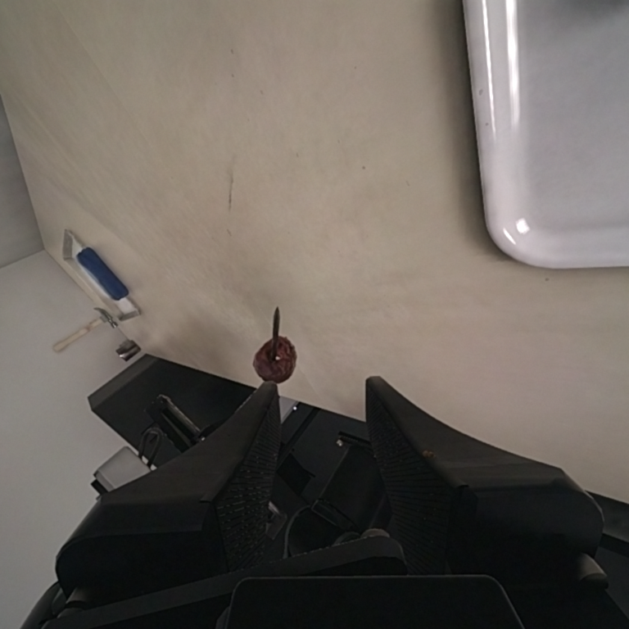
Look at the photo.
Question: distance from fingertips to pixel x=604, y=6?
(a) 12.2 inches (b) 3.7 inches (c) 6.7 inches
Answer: c

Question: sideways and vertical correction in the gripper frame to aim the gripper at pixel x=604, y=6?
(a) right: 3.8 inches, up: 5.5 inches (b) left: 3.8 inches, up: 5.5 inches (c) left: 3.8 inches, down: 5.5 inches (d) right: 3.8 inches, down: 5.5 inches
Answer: a

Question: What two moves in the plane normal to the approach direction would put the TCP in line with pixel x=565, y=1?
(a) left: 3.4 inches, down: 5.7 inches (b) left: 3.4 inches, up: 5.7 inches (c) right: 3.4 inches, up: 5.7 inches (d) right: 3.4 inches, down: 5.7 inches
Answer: c

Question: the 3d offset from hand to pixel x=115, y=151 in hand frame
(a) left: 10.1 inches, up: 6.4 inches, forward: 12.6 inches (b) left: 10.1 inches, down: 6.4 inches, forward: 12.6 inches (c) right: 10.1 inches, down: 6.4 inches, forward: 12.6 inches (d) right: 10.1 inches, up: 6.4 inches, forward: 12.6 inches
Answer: a

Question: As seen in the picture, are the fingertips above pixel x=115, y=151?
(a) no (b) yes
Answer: a

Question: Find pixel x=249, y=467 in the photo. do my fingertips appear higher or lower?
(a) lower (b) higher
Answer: b

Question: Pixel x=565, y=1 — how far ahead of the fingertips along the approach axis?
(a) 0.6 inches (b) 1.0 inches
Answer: b

